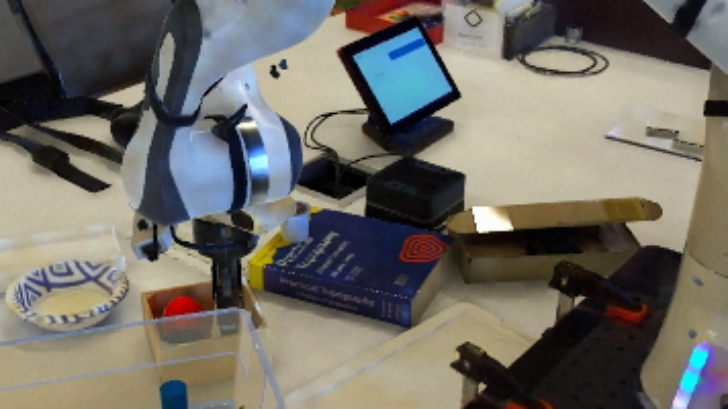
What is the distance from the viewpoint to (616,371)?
95.5 cm

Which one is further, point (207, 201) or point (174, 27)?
point (207, 201)

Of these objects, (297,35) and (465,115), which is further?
(465,115)

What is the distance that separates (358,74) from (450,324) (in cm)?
59.1

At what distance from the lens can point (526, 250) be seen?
1479mm

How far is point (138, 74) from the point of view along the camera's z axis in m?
2.47

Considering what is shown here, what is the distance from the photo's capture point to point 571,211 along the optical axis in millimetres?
1378

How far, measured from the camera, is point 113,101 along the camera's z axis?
1.99 metres

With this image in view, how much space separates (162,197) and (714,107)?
0.51 metres

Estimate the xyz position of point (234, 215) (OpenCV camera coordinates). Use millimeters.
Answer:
(-143, 13, 1098)

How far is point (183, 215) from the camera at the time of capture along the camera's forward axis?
984mm

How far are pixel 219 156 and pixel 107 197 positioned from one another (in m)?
0.69

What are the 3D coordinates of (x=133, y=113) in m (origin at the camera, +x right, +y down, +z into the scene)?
(-0.409, -0.161, 1.789)

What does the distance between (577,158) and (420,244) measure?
0.53 m

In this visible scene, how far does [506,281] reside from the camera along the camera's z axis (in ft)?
4.61

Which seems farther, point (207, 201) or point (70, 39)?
point (70, 39)

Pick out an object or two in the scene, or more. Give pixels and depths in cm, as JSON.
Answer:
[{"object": "blue patterned bowl", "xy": [72, 285], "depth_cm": 135.1}, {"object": "blue book", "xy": [348, 268], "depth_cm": 134.0}, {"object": "black bag", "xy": [84, 107], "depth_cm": 190.8}]

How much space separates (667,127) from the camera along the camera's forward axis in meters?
1.93
